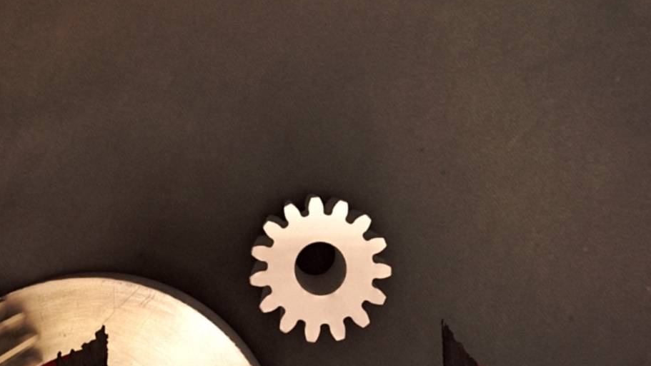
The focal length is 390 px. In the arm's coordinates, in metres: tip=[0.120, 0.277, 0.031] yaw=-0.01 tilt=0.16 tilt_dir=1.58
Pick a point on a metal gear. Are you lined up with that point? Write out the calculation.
Metal gear: pixel (280, 275)
Spot straight below the gripper: (279, 304)
Offset right in the picture ≈ 0.001 m
Offset up in the picture ≈ 0.009 m
Picture right, in the arm's axes = (cos(yaw), sin(yaw)) = (cos(-0.01), sin(-0.01)) = (1.000, -0.010)
Picture up, in the arm's axes = (-sin(yaw), cos(yaw)) = (0.010, 1.000)
Move = offset right × picture right + offset up × picture up = 0.001 × (1.000, -0.010) + 0.009 × (0.010, 1.000) = (0.001, 0.009) m
Goal = tip + move = (0.120, 0.277) + (0.001, 0.009) = (0.121, 0.286) m
Length of the move = √(0.001² + 0.009²) = 0.009 m
Lined up (within 0.02 m)? 0.009 < 0.02, so yes
